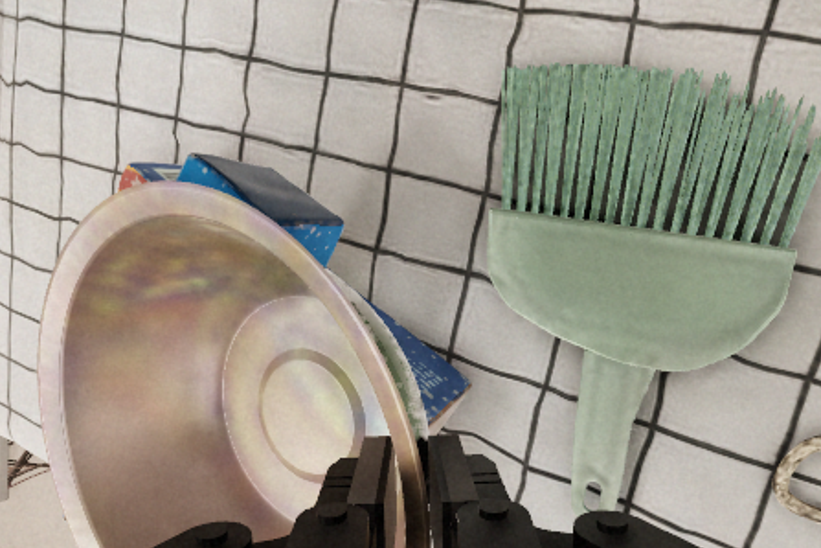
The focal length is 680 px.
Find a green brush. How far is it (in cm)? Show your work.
Location: (641, 273)
Opposite edges: (490, 278), (782, 305)
Size in pixels = √((782 − 490)² + (305 − 278)²) = 293 px
True size ≈ 11.2 cm
Depth = focal length × true size ÷ size in pixels = 680 × 11.2 ÷ 293 = 26.0 cm
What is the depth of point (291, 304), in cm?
19.6
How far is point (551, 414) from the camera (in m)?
0.307
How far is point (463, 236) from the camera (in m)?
0.312
